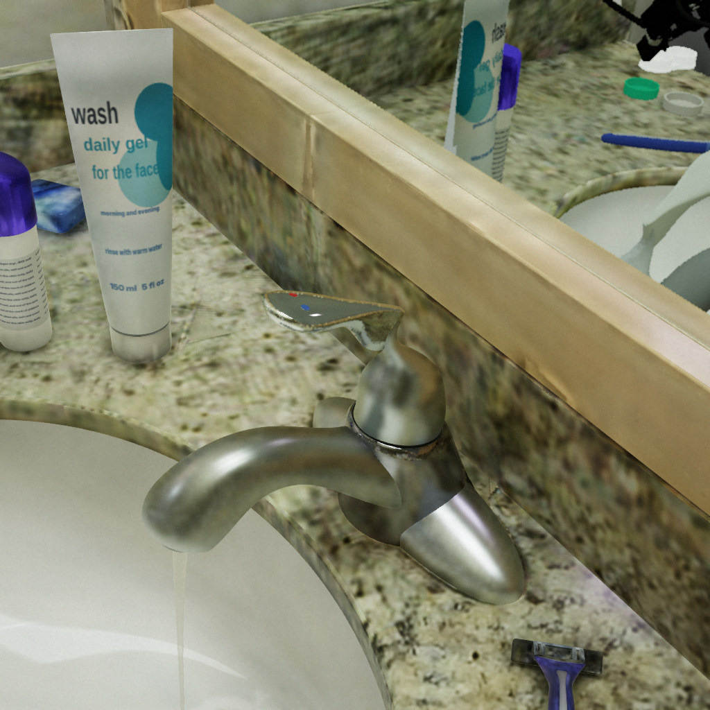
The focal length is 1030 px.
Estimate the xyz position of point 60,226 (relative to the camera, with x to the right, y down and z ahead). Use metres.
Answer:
(-0.207, -0.090, 0.726)

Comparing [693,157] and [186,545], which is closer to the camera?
[693,157]

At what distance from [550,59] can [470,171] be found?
0.270ft

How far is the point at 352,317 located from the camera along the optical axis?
1.415 feet

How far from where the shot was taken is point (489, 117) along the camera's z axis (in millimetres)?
489

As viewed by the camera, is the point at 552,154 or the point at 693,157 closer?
the point at 693,157

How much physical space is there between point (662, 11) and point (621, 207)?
0.271ft

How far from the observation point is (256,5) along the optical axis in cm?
63.7

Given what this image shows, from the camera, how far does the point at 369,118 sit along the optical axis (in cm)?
57.3

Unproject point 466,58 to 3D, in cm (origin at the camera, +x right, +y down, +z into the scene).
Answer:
(5.3, -14.0, 48.9)

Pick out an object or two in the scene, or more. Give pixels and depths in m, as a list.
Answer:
- purple razor (569, 662): 0.442 m
- tap handle (412, 404): 0.469 m
- running water (180, 561): 0.459 m

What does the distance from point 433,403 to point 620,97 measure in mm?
156

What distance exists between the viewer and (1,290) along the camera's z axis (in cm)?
59.2

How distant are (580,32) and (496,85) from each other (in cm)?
6.0

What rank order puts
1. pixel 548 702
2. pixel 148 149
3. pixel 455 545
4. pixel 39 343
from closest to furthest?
1. pixel 548 702
2. pixel 455 545
3. pixel 148 149
4. pixel 39 343

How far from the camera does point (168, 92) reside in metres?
0.54

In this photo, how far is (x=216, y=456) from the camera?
0.44 m

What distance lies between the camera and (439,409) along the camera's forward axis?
1.578ft
